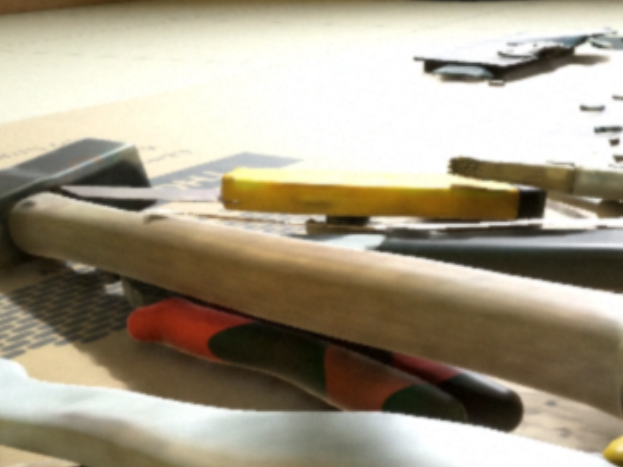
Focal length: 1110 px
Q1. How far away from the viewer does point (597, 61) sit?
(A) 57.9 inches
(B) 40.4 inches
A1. B

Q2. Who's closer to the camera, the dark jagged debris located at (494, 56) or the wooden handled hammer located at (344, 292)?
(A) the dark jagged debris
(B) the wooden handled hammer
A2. B

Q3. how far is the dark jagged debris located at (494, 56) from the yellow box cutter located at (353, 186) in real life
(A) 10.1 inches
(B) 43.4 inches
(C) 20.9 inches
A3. C

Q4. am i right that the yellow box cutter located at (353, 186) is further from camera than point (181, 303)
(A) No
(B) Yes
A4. B

